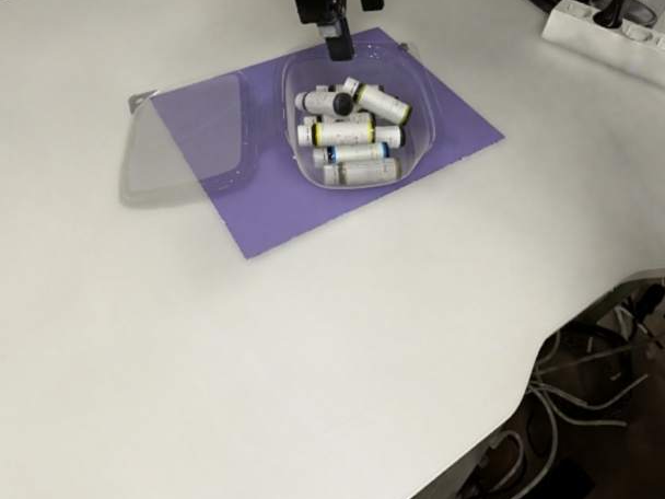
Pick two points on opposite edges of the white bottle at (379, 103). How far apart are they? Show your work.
Real size ~ 6.4 cm
Opposite edges: (355, 91), (409, 118)
Size in the image = sqrt((409 - 355)**2 + (118 - 91)**2) = 60 px
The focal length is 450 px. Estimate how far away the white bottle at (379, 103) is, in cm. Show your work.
Distance from the camera = focal length * real size / size in the image = 450 * 6.4 / 60 = 48.0 cm
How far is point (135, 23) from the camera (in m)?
0.612
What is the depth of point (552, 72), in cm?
59.9
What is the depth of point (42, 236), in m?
0.411
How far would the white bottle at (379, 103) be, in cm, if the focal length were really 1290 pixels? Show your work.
Distance from the camera = focal length * real size / size in the image = 1290 * 6.4 / 60 = 137.6 cm
